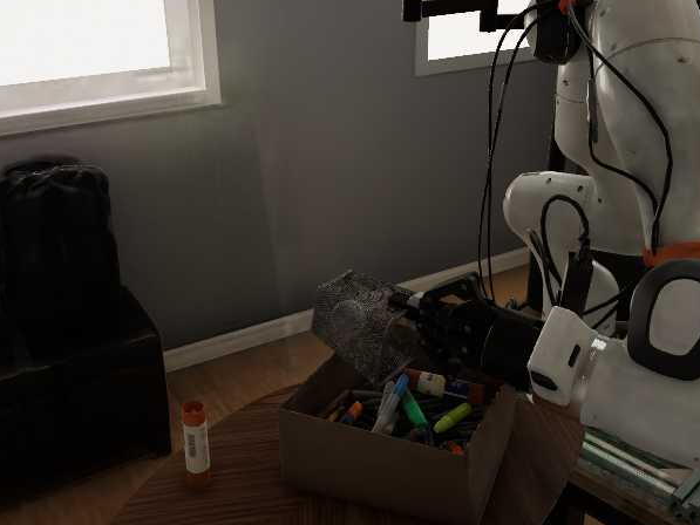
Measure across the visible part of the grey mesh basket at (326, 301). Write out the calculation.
Real span ≈ 14.6 cm
Edge pixels: (328, 281), (415, 357)
Span in the image = √((415 − 328)² + (357 − 281)²) = 116 px
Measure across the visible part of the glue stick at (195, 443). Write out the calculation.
Real span ≈ 8.3 cm
Edge pixels: (192, 400), (198, 473)
Span in the image = √((198 − 192)² + (473 − 400)²) = 73 px
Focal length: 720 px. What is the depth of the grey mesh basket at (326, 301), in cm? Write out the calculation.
Depth = focal length × real span ÷ span in the image = 720 × 14.6 ÷ 116 = 90.6 cm
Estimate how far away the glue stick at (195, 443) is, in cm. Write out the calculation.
Depth = focal length × real span ÷ span in the image = 720 × 8.3 ÷ 73 = 81.9 cm
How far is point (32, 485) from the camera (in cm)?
212.2
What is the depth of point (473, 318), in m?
0.741
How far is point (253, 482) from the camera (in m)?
0.831
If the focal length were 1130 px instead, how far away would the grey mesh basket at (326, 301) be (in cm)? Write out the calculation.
Depth = focal length × real span ÷ span in the image = 1130 × 14.6 ÷ 116 = 142.2 cm
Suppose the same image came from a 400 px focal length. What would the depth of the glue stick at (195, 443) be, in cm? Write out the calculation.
Depth = focal length × real span ÷ span in the image = 400 × 8.3 ÷ 73 = 45.5 cm
